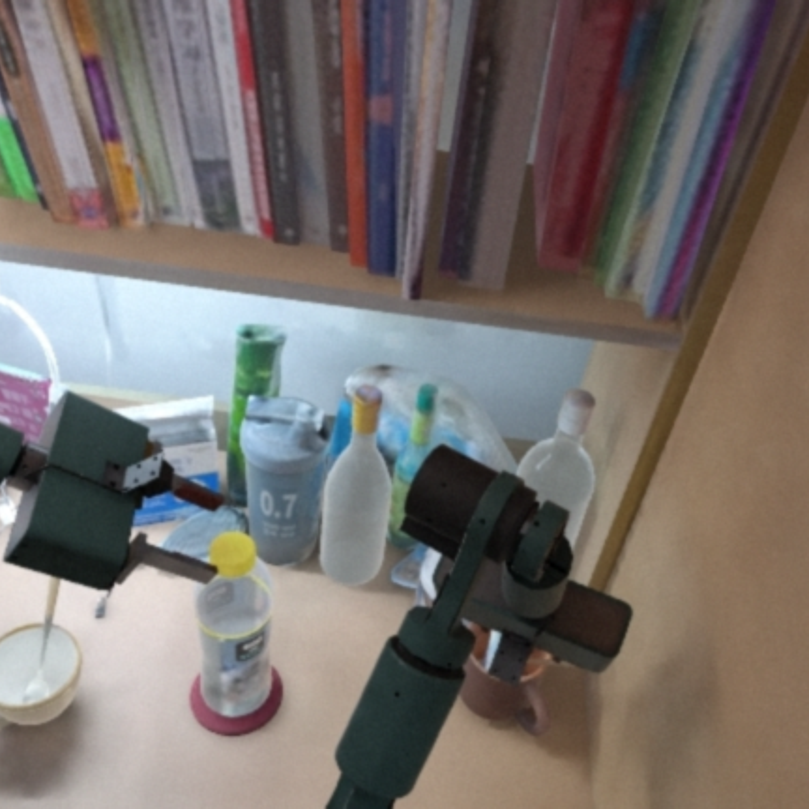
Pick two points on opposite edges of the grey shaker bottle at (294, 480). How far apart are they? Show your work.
Physical size ~ 8.1 cm
Edges: (247, 480), (323, 480)
Size in the image = 323 - 247 = 76 px
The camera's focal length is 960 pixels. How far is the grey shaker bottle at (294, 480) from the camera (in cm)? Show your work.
Depth = focal length * physical size / size in the image = 960 * 8.1 / 76 = 102.3 cm
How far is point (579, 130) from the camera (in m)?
0.738
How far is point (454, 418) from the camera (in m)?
1.075
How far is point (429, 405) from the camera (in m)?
1.020
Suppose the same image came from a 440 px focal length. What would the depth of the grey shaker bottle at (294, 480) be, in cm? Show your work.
Depth = focal length * physical size / size in the image = 440 * 8.1 / 76 = 46.9 cm
